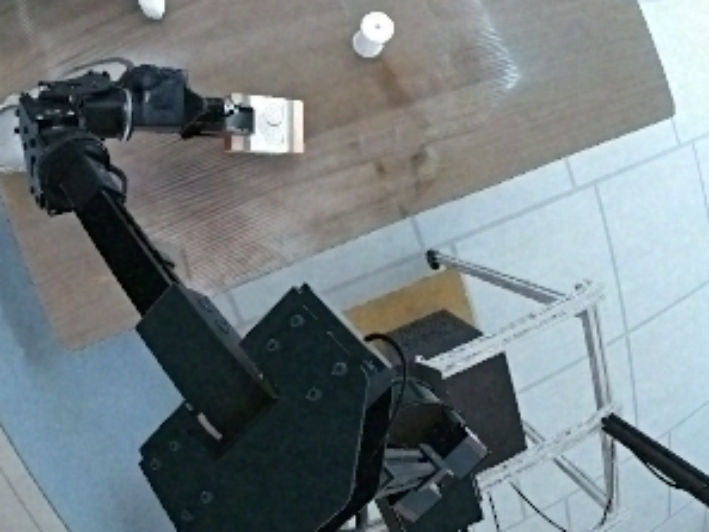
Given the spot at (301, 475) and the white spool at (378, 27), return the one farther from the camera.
Of the spot at (301, 475) and the white spool at (378, 27), the more remote from the camera is the white spool at (378, 27).
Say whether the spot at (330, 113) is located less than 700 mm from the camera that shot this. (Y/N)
Y
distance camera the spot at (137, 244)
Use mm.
Along the camera's viewing axis, the spot at (137, 244) is 208 mm out.
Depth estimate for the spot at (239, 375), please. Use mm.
Seen from the camera, the spot at (239, 375) lies at a depth of 175 mm.
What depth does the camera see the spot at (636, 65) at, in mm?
Measured from the camera, the spot at (636, 65) is 506 mm away.
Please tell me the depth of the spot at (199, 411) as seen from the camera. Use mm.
The distance between the camera and the spot at (199, 411) comes out to 175 mm.
